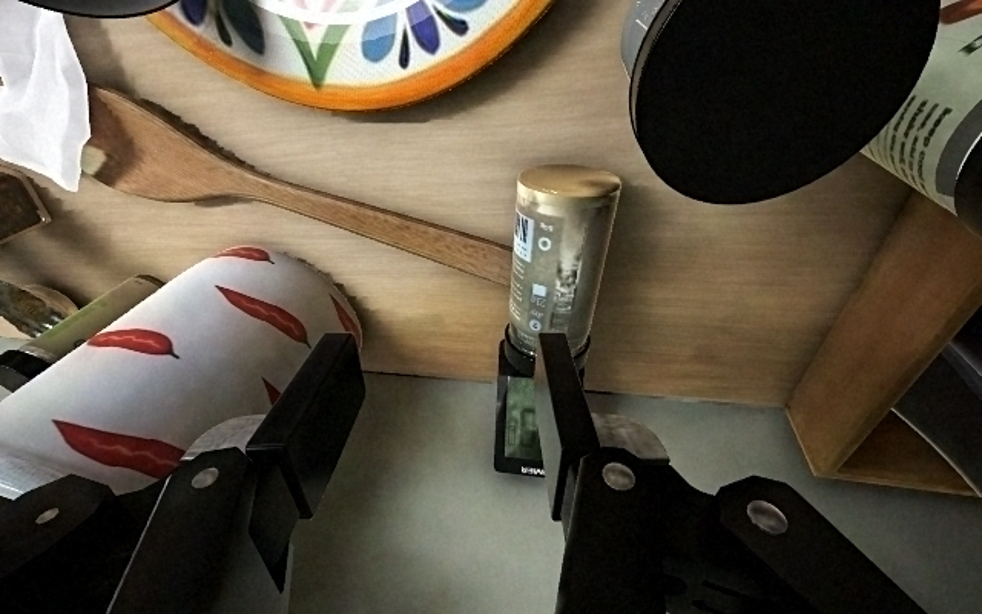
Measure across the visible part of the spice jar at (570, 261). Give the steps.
Real size ≈ 4.5 cm
Endpoints: (512, 258), (604, 264)
Size in pixels = √((604 − 512)² + (264 − 258)²) = 92 px
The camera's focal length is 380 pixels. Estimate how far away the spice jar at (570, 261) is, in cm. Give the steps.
Distance from the camera = focal length × real size / size in pixels = 380 × 4.5 / 92 = 18.6 cm
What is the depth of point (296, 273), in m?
0.27
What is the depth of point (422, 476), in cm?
27.3
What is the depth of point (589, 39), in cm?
16.2
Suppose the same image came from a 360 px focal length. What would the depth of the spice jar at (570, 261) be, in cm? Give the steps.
Distance from the camera = focal length × real size / size in pixels = 360 × 4.5 / 92 = 17.6 cm
